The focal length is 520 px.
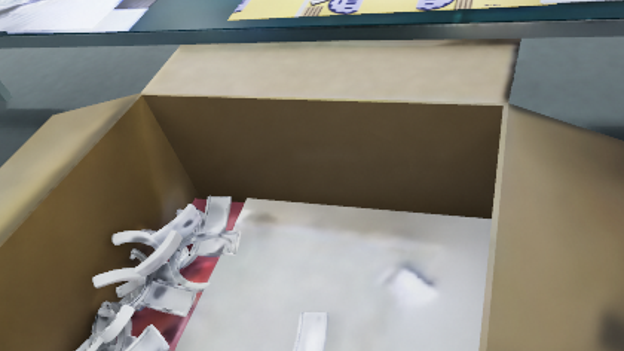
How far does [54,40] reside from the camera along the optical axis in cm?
74.7

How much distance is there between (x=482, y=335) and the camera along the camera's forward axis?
0.310 meters

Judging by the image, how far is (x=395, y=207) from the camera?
606 mm

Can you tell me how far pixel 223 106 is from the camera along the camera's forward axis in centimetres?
58.1

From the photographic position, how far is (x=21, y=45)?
776 mm

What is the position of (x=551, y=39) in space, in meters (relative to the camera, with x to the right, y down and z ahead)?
(0.802, -0.453, 1.620)

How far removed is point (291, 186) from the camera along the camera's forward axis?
2.101ft

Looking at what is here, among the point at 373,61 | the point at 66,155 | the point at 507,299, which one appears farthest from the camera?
the point at 66,155

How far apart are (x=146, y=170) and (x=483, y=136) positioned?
388mm

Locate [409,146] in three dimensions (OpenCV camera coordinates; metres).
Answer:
(0.101, -0.030, 0.521)

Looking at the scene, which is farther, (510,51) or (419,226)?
(419,226)

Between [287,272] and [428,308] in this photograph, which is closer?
[428,308]

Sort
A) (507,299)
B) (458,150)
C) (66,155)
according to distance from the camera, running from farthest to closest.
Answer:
(66,155) → (458,150) → (507,299)

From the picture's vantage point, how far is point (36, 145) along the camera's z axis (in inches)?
25.43

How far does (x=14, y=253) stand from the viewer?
503mm

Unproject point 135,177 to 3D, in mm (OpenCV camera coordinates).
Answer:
(-195, 0, 623)

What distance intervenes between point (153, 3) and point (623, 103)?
1243 mm

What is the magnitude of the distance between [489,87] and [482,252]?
17.4cm

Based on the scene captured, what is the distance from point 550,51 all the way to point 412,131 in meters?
1.318

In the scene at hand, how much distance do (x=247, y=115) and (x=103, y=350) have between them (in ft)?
0.890

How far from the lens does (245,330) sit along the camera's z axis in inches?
21.43

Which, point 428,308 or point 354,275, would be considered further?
point 354,275

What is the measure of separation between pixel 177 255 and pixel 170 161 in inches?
4.78
